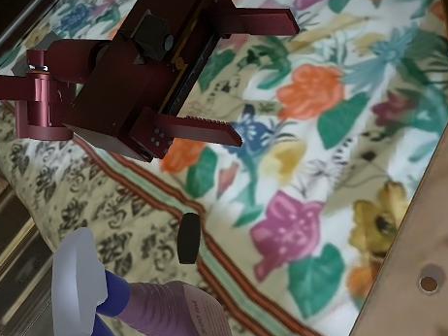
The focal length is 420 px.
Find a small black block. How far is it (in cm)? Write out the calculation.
Pixel: (184, 239)
Edges: (188, 212), (188, 264)
Span in the image = 264 − 212 = 52 px
Real span ≈ 6.9 cm
Distance from the camera = focal length × real span / span in the image = 420 × 6.9 / 52 = 55.7 cm
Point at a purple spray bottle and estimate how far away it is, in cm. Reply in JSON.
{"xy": [204, 332], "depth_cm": 40.4}
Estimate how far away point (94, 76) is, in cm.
38.0
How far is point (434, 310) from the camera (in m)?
0.15
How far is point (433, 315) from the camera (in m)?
0.15
